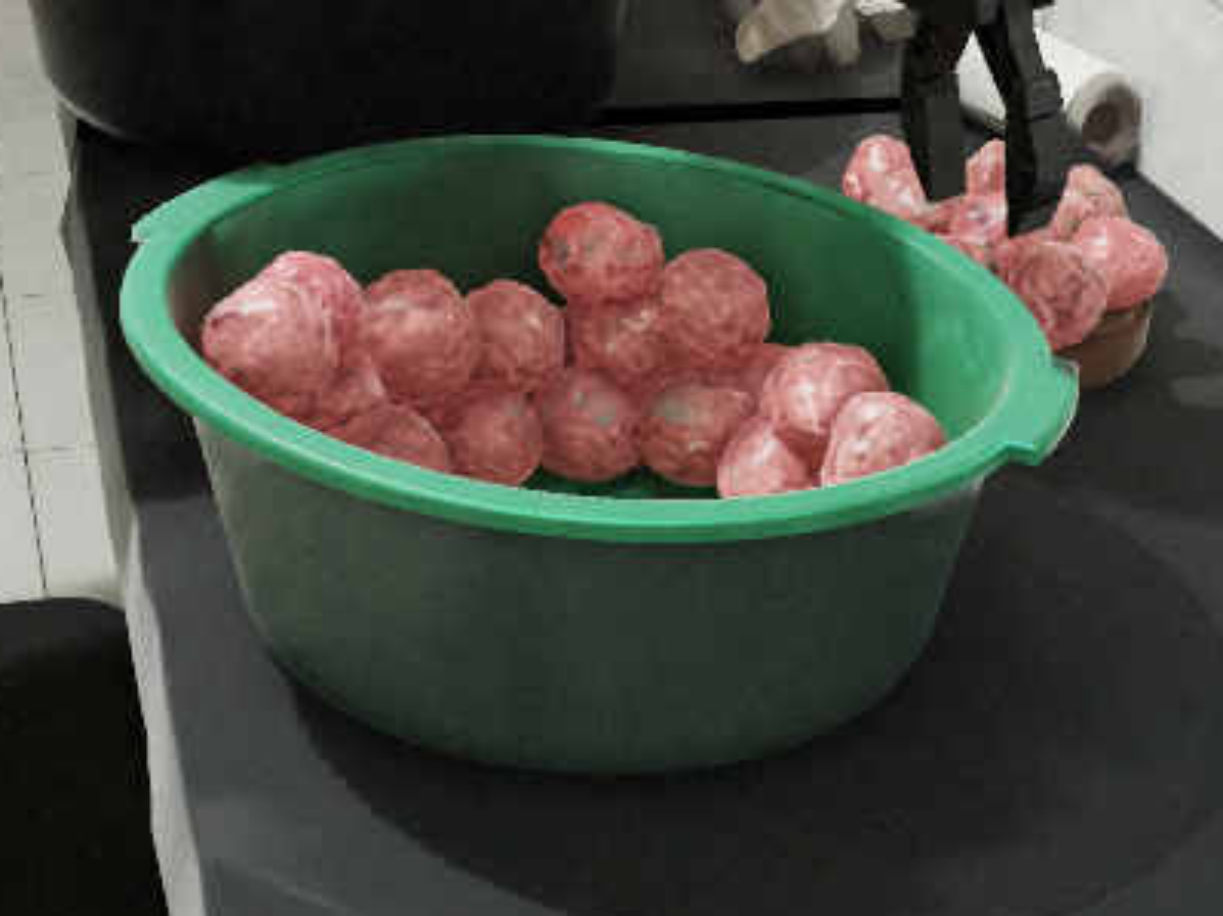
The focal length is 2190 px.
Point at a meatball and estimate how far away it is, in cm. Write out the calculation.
Location: (583, 271)
Edge pixels: (545, 233), (649, 285)
Span in pixels = √((649 - 545)² + (285 - 233)²) = 116 px
Real span ≈ 6.3 cm
Depth = focal length · real span / span in pixels = 2190 · 6.3 / 116 = 118.9 cm
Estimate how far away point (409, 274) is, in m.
1.17
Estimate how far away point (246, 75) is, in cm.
152.2
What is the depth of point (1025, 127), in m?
1.20
